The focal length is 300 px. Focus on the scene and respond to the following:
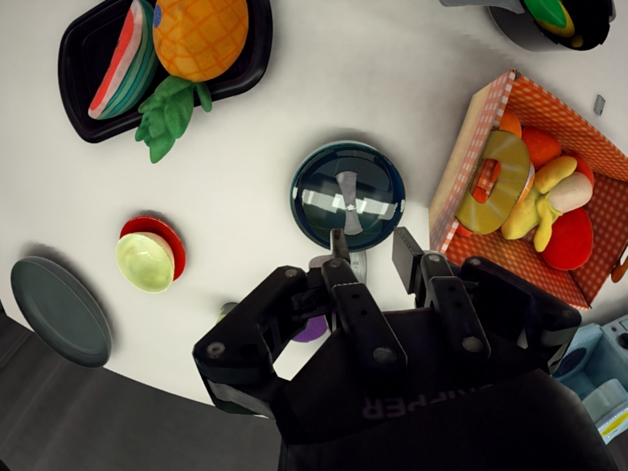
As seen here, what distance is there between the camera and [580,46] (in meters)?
0.168

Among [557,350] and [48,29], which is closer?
[557,350]

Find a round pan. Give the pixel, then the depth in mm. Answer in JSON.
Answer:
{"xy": [371, 213], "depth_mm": 290}

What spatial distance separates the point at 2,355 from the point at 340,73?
1555 millimetres

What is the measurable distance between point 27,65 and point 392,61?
18.86 inches

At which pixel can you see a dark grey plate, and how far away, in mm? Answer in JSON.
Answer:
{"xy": [51, 309], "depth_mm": 419}

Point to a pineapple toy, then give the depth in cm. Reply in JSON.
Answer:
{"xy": [203, 56], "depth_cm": 19.6}

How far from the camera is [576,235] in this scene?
0.251 m

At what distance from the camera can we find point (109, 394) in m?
0.848

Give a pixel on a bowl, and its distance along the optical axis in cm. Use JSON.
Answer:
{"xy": [141, 267], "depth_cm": 35.0}

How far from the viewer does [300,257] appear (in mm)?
355

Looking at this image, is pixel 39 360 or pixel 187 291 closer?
pixel 187 291

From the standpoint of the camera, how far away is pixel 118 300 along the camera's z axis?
0.400 metres

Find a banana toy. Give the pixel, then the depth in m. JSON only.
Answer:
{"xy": [541, 209], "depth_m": 0.248}

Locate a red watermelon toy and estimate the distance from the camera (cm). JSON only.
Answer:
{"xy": [133, 70], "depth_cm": 21.6}

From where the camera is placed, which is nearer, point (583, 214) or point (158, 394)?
point (583, 214)

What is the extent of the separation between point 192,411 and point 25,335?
89.1 centimetres

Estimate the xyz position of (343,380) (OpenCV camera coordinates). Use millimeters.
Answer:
(8, 38, 73)

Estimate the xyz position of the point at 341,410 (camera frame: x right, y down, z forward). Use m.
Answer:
(0.006, 0.041, 0.064)

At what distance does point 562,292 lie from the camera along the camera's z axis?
269mm

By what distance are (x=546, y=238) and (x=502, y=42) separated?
216 mm

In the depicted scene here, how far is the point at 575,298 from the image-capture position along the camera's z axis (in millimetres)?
268

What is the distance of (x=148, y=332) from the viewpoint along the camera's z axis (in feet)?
1.401
